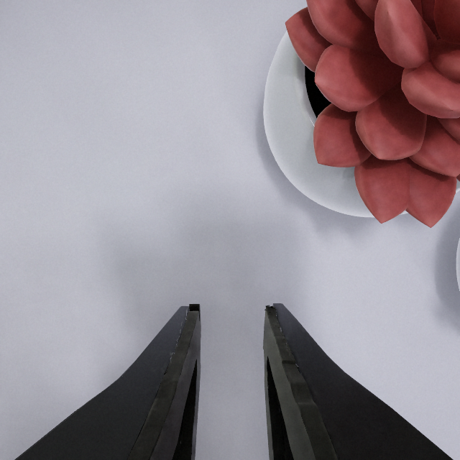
> Compute the distance along the gripper's forward axis from the finger tips to the point at (353, 56). I need it in inches.
0.4 inches
> Is the point at (300, 73) found on the right side of the jaws from the camera's view? Return a boolean.
true
> I want to know the distance between the gripper fingertips and the point at (330, 204). I need it in inches.
1.7 inches
> Estimate how much forward motion is left before the fingertips draw level with the point at (300, 73). I need it in inches.
0.7 inches
